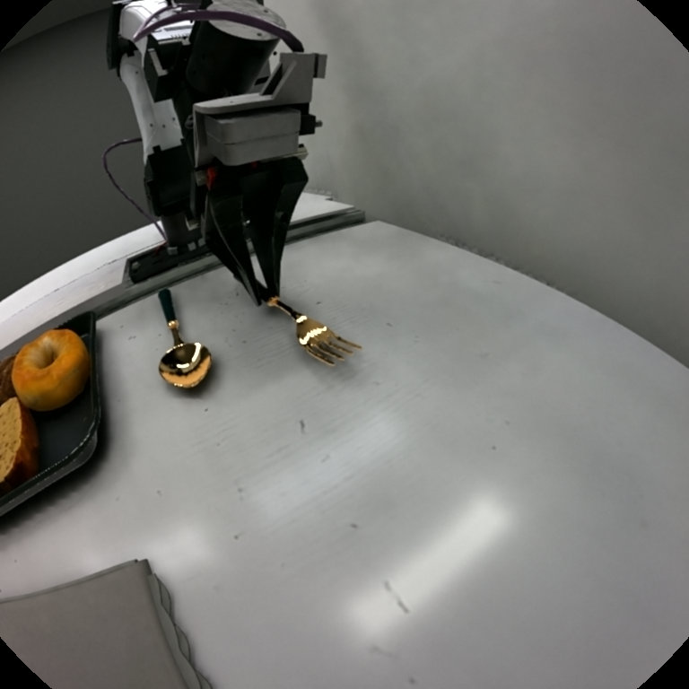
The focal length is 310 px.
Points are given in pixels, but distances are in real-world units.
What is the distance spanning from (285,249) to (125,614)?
412mm

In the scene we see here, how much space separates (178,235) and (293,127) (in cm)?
32.0

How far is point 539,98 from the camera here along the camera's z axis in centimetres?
19.3

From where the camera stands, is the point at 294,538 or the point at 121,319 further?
the point at 121,319

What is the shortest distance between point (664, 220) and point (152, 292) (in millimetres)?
593

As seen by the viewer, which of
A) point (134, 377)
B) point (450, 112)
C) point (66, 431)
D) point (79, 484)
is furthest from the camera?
point (450, 112)

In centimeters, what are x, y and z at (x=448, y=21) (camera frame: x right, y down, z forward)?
(11.9, -37.1, 20.3)

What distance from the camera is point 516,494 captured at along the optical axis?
0.124 metres

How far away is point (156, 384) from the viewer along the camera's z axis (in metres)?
0.208

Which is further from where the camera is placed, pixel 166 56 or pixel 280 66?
pixel 166 56

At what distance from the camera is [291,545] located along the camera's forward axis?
0.118 metres

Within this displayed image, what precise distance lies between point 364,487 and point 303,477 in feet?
0.102

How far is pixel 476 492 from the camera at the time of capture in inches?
5.11

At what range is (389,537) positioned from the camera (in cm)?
11.8

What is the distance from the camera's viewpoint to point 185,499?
135 mm

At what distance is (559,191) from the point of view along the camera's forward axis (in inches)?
9.16

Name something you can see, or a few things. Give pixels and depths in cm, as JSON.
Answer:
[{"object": "golden bagel", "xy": [44, 385], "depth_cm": 16.3}, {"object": "spoon", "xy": [177, 361], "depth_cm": 21.8}, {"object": "gold fork", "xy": [306, 338], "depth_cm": 21.3}]

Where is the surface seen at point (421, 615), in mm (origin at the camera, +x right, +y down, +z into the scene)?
(30, 107, 88)
